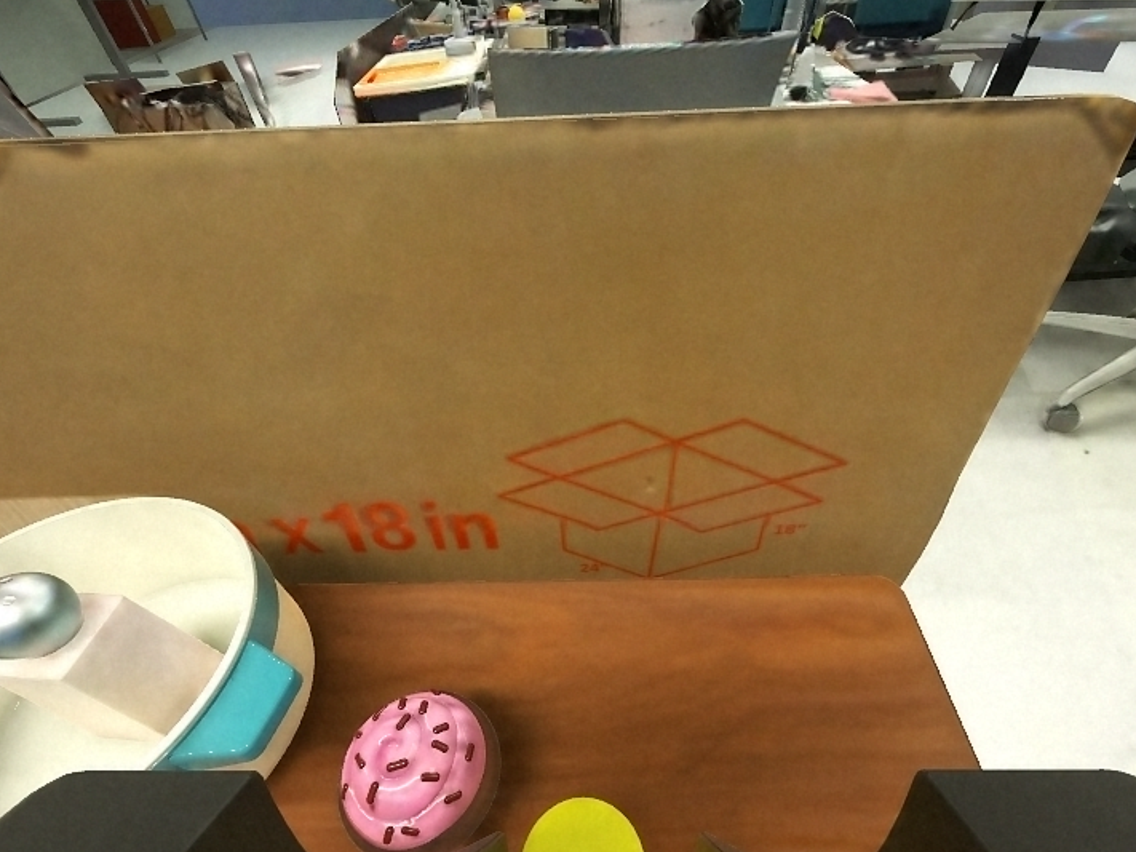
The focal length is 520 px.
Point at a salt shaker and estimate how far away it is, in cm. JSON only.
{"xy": [111, 638], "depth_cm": 16.9}
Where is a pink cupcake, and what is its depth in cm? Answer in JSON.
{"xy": [417, 763], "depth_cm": 14.9}
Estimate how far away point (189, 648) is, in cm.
19.8
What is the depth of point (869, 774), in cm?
18.8
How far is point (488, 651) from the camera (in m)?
0.222
